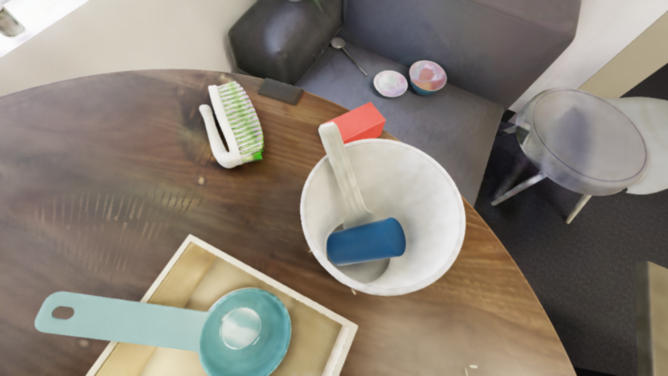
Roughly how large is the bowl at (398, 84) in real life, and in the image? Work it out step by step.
Real size ≈ 15.6 cm
Opposite edges: (373, 83), (407, 83)
Size in the image = 407 - 373 = 34 px
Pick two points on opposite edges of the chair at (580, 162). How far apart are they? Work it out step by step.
Real size ≈ 56.9 cm
Opposite edges: (578, 211), (584, 91)
Size in the image = √((584 - 578)² + (211 - 91)²) = 120 px
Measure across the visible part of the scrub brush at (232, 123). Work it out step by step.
Real size ≈ 5.4 cm
Opposite edges: (207, 131), (256, 116)
Size in the image = √((256 - 207)² + (131 - 116)²) = 51 px
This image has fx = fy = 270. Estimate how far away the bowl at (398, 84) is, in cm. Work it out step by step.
Distance from the camera = focal length · real size / size in the image = 270 · 15.6 / 34 = 123.9 cm
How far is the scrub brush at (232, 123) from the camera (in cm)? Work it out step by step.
Distance from the camera = focal length · real size / size in the image = 270 · 5.4 / 51 = 28.6 cm
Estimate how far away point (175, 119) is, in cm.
30.5
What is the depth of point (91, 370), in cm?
15.5
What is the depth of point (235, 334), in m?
0.207
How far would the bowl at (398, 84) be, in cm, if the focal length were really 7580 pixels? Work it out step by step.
Distance from the camera = focal length · real size / size in the image = 7580 · 15.6 / 34 = 3477.9 cm
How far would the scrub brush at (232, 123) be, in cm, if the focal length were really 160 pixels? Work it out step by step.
Distance from the camera = focal length · real size / size in the image = 160 · 5.4 / 51 = 16.9 cm
